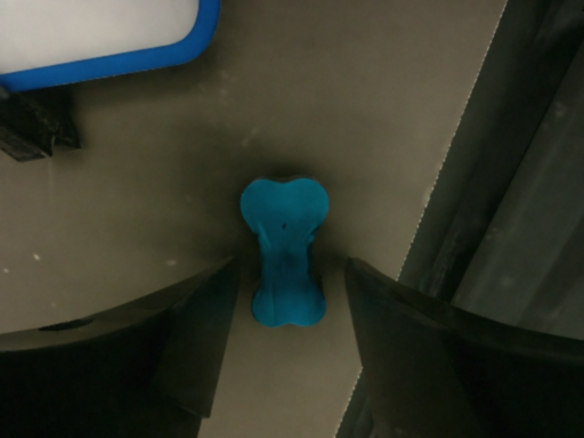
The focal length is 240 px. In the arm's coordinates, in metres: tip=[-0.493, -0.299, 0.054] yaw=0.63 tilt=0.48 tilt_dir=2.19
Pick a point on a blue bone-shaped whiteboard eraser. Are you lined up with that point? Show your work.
Blue bone-shaped whiteboard eraser: at (298, 197)
Going straight down, the gripper lands at: (290, 249)
Offset right in the picture ≈ 0.003 m
Offset up in the picture ≈ 0.030 m
Picture right, in the arm's axes = (cos(yaw), sin(yaw)) = (cos(0.63), sin(0.63)) = (0.808, 0.589)
Picture up, in the arm's axes = (-sin(yaw), cos(yaw)) = (-0.589, 0.808)
Move = offset right · picture right + offset up · picture up = 0.003 · (0.808, 0.589) + 0.030 · (-0.589, 0.808) = (-0.015, 0.026) m
Target = tip + move = (-0.493, -0.299) + (-0.015, 0.026) = (-0.508, -0.273) m
Distance to move = √((-0.015)² + 0.026²) = 0.030 m
Lined up (within 0.02 m)? 0.030 ≥ 0.02, so no
